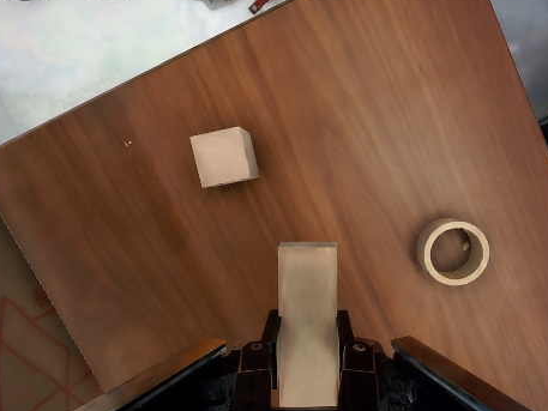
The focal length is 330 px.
[request] Which is closest to the camera between point 188,58 and point 29,288?
a: point 29,288
b: point 188,58
[reply] b
[request] Based on this photo, what's the distance between the small wooden cube at 220,156 and the light wooden ring at 422,246?
a: 21.2 cm
b: 13.3 cm
c: 54.5 cm
d: 34.0 cm
[reply] b
[request] Estimate the real-world distance between point 37,167 and point 369,218.
a: 46.5 cm
b: 10.0 cm
c: 100.2 cm
d: 21.6 cm
[reply] d
[request] Compute the norm of the vector from point 62,342 to point 29,288.
a: 4.3 cm
b: 6.8 cm
[reply] a
[request] Distance of point 188,58 relative to point 283,337?
a: 26.8 cm
b: 17.4 cm
[reply] b
[request] Camera-to-point 37,167 range?
a: 7.3 cm
b: 13.0 cm
c: 23.1 cm
[reply] c
[request] Is the light wooden ring at 422,246 less than 41 cm away from where the picture was taken?
a: Yes
b: No
[reply] a
